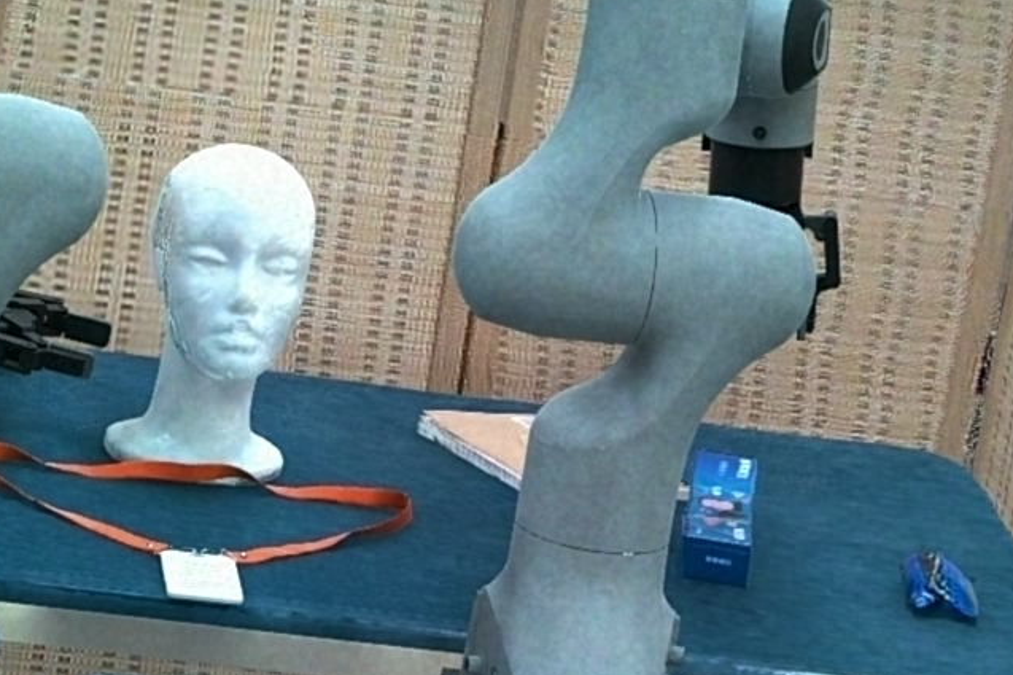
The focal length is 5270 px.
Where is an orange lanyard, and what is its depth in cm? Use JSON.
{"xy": [155, 468], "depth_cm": 424.8}
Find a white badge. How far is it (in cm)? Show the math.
Pixel: (210, 581)
Opposite edges: (164, 572), (238, 577)
Apparent size = sqrt((238 - 164)^2 + (577 - 572)^2) = 74 px
Real size: about 5.8 cm
Distance = focal length * real size / apparent size = 5270 * 5.8 / 74 = 413.1 cm
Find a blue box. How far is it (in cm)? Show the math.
Pixel: (729, 538)
Opposite edges: (682, 516), (751, 521)
Apparent size = sqrt((751 - 682)^2 + (521 - 516)^2) = 69 px
Real size: about 5.7 cm
Distance = focal length * real size / apparent size = 5270 * 5.7 / 69 = 435.3 cm
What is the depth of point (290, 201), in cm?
421.0
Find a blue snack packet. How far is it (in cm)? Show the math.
Pixel: (931, 593)
Opposite edges: (900, 577), (973, 587)
Apparent size = sqrt((973 - 900)^2 + (587 - 577)^2) = 74 px
Real size: about 6.0 cm
Distance = focal length * real size / apparent size = 5270 * 6.0 / 74 = 427.3 cm
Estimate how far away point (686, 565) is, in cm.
421.6
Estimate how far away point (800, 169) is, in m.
4.195
